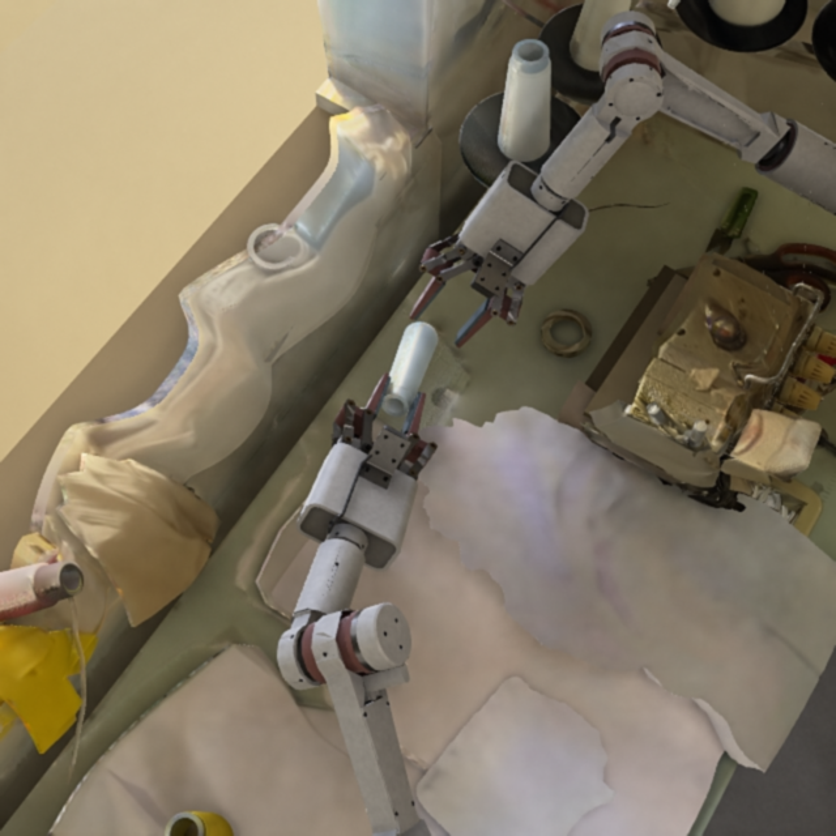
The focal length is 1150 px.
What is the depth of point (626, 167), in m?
1.39
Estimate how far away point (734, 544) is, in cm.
108.8
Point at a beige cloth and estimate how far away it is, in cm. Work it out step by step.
Pixel: (116, 521)
Edge pixels: (90, 552), (188, 488)
Apparent size = √((188 - 90)² + (552 - 488)²) = 117 px
Physical size ≈ 11.4 cm
Depth = focal length × physical size / apparent size = 1150 × 11.4 / 117 = 112.1 cm
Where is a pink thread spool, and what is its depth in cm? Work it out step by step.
Pixel: (45, 585)
Edge pixels: (31, 565), (44, 608)
Apparent size = √((44 - 31)² + (608 - 565)²) = 45 px
Physical size ≈ 3.8 cm
Depth = focal length × physical size / apparent size = 1150 × 3.8 / 45 = 97.1 cm
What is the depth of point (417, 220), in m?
1.33
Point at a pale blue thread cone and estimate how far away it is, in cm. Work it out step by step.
Pixel: (413, 348)
Edge pixels: (393, 363), (424, 375)
Apparent size = √((424 - 393)² + (375 - 363)²) = 33 px
Physical size ≈ 3.2 cm
Depth = focal length × physical size / apparent size = 1150 × 3.2 / 33 = 111.5 cm
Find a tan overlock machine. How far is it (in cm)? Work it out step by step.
Pixel: (691, 345)
Edge pixels: (644, 459), (747, 266)
Apparent size = √((747 - 644)² + (459 - 266)²) = 219 px
Physical size ≈ 21.0 cm
Depth = focal length × physical size / apparent size = 1150 × 21.0 / 219 = 110.3 cm
